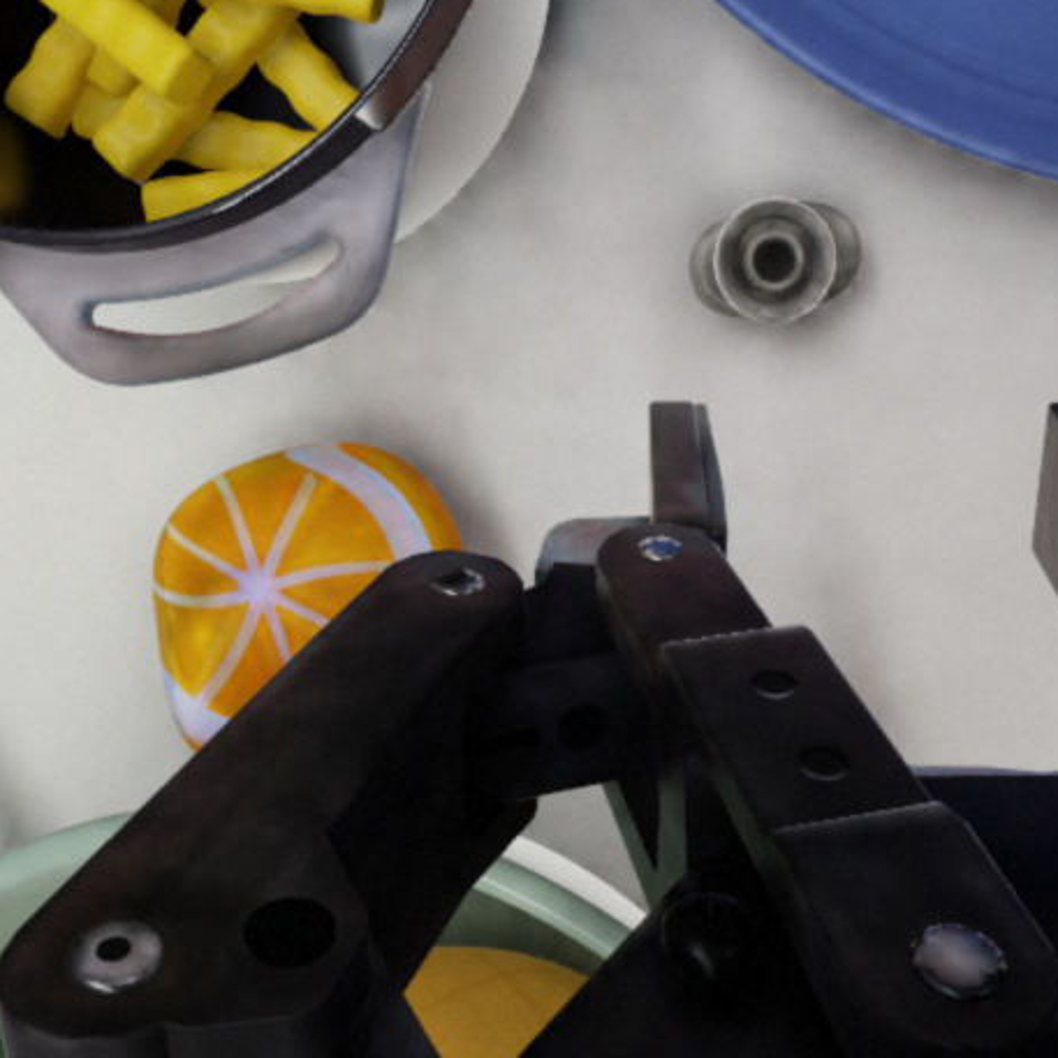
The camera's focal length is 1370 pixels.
How wide should I open the fingers to get around the small grey knob? Answer in cm. Answer: 2.1
Looking at this photo, what's the depth of the yellow food seen at (96, 5)? Answer in cm. Answer: 22.8
What depth does the camera see the small grey knob at? Answer in cm. Answer: 23.5
Let me know the length of the small grey knob. Answer in cm. Answer: 2.9
